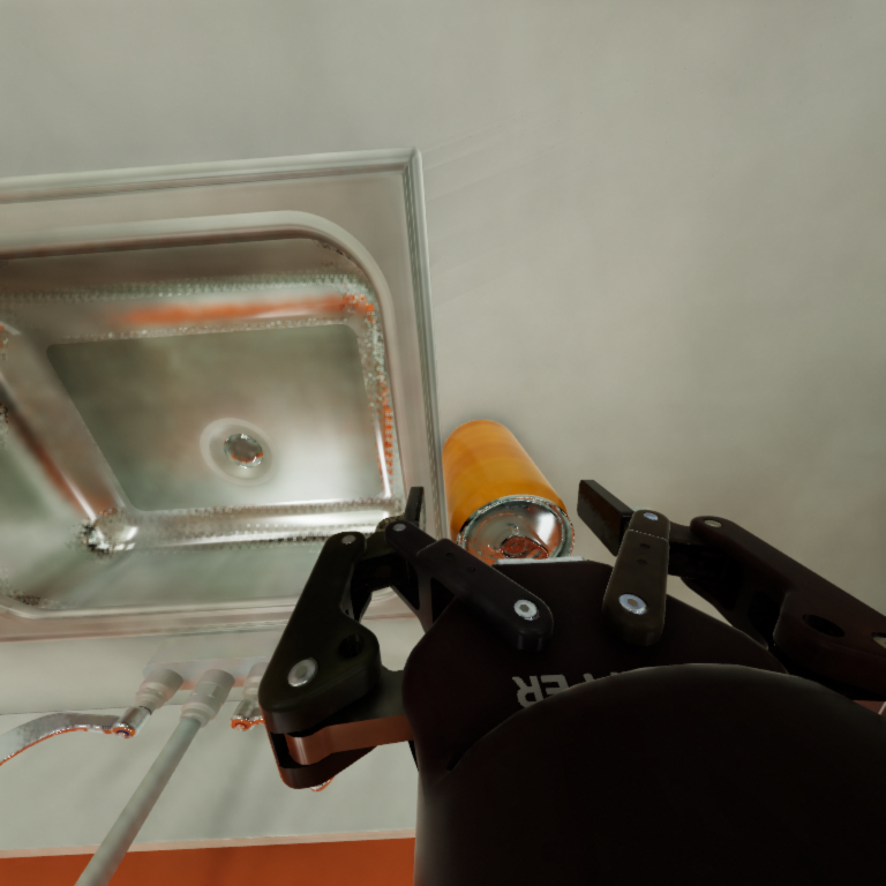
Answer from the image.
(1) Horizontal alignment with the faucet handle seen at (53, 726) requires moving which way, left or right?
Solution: Left.
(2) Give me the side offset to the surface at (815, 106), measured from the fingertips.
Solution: Right: 16.4 cm.
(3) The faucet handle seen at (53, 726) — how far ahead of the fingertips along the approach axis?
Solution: 2.2 cm.
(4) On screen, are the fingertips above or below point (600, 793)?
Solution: Above.
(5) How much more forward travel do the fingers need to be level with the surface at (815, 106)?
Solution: 3.6 cm.
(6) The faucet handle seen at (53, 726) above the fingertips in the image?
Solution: No.
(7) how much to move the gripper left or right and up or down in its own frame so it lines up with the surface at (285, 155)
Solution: Left: 11.5 cm and up: 17.8 cm.
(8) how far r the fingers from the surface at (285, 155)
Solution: 21.5 cm.
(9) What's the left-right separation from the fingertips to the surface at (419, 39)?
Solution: Left: 4.2 cm.
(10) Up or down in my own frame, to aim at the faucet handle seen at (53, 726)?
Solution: Down.
